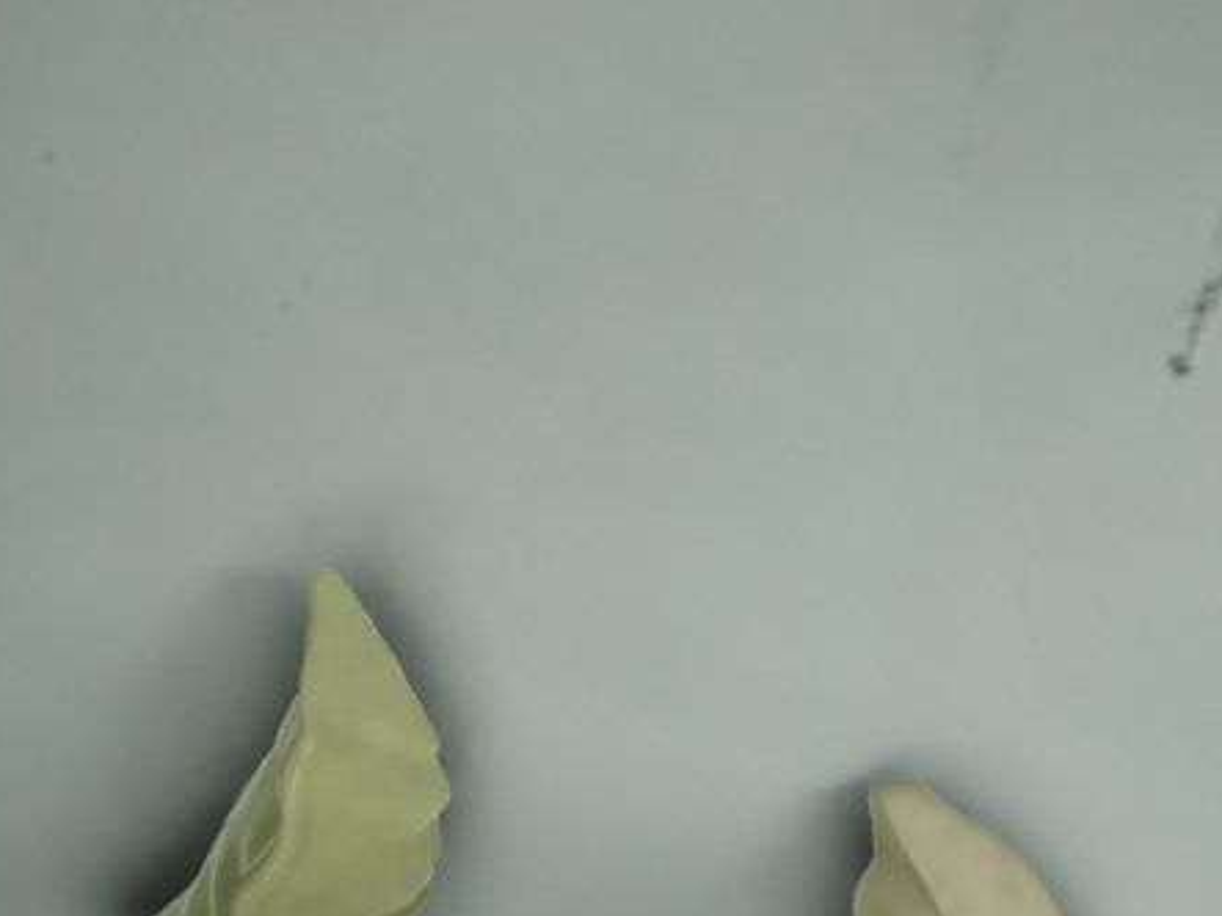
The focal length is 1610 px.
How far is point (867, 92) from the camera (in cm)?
17.9
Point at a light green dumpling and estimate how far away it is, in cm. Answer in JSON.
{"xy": [299, 848], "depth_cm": 17.0}
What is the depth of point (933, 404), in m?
0.185
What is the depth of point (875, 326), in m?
0.184
